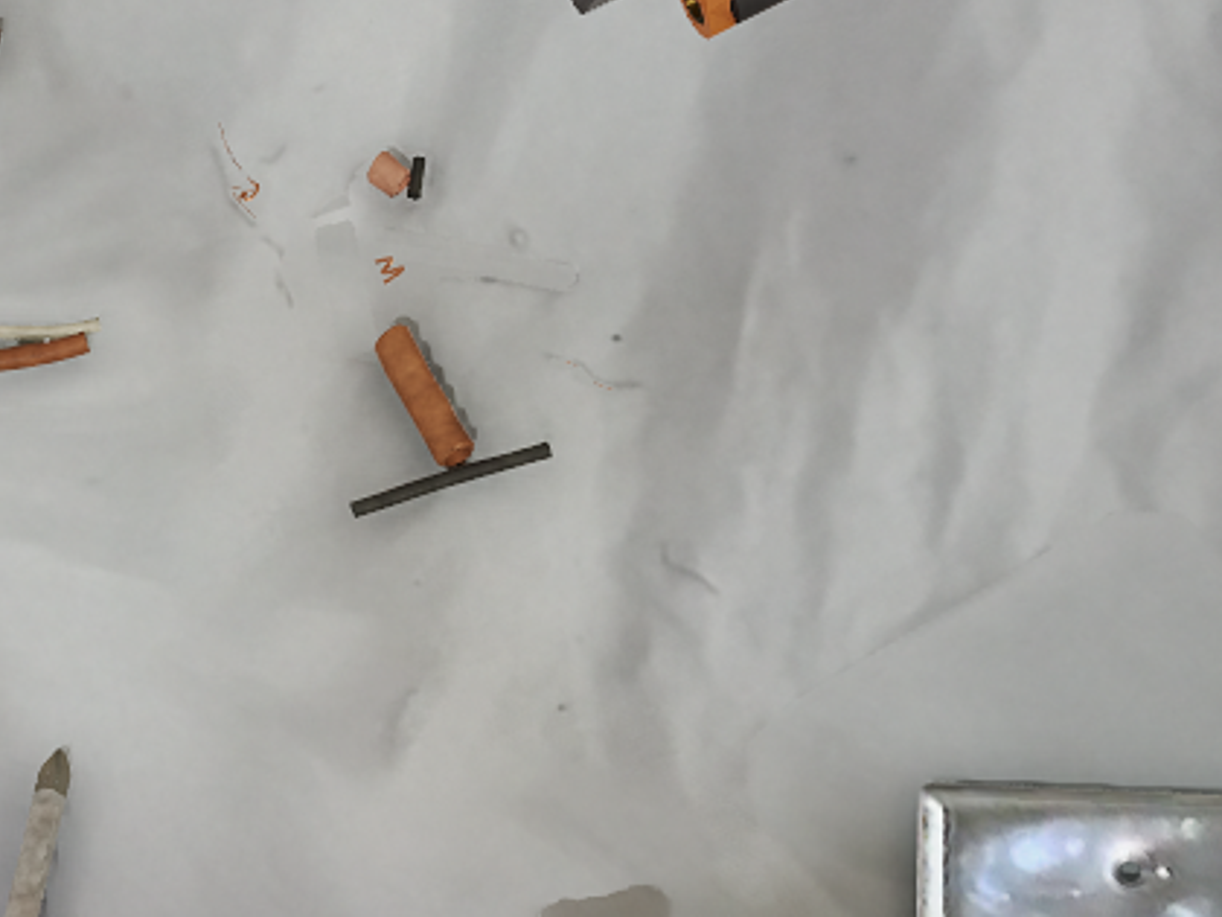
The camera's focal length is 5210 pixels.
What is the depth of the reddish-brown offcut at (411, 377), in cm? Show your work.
Actual span ~ 2.7 cm
Edges: (385, 332), (460, 462)
Apparent span = sqrt((460 - 385)**2 + (462 - 332)**2) = 150 px
Distance = focal length * actual span / apparent span = 5210 * 2.7 / 150 = 93.8 cm
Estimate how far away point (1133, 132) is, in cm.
96.4
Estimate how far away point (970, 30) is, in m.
0.978
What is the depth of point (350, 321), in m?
0.955
